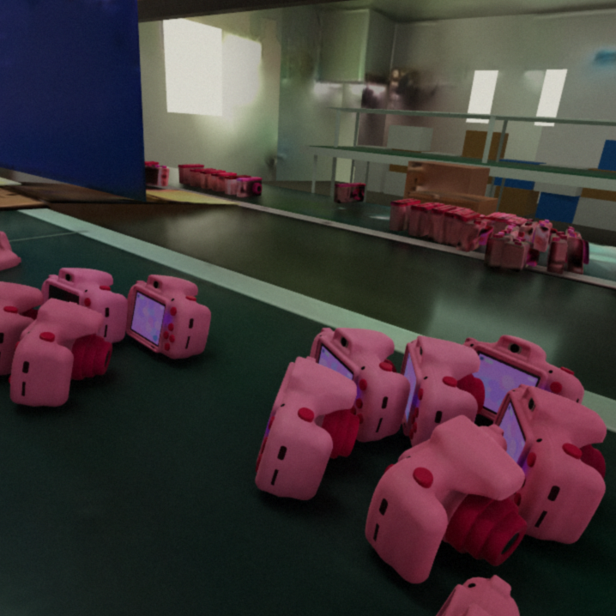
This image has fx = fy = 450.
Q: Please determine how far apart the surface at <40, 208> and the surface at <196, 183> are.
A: Approx. 599 mm.
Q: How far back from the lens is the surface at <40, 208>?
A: Approx. 834 mm.
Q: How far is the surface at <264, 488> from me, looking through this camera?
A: Approx. 227 mm.
